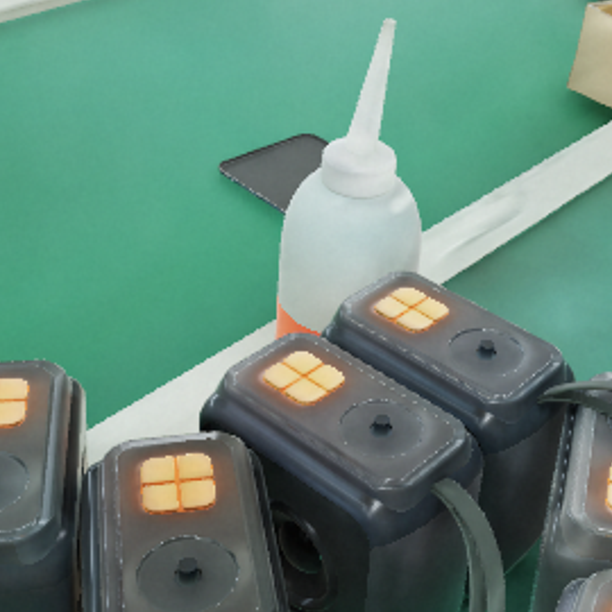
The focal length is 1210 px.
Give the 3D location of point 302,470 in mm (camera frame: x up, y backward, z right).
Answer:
(-50, -385, 0)

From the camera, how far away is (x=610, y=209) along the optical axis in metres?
0.688

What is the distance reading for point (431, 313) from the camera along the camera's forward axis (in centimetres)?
44.0

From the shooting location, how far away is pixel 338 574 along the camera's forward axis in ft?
1.313

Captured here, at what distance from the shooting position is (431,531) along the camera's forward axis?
0.385m

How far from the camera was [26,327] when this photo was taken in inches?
23.39

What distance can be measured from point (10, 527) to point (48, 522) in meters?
0.010

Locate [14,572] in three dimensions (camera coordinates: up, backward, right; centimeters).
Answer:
(-7.2, -35.5, -7.8)

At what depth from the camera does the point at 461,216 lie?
26.53 inches

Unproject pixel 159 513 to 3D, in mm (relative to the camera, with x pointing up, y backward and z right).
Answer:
(-58, -360, -40)

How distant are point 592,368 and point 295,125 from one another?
0.289 metres

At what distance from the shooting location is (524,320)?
23.50 inches

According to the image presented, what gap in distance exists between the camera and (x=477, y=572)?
13.90 inches

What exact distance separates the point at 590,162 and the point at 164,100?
27.7 centimetres

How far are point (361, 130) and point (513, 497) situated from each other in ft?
0.507

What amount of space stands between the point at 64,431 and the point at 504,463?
5.59 inches

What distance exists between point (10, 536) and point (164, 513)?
0.041 m

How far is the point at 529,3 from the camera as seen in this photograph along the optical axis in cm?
97.4
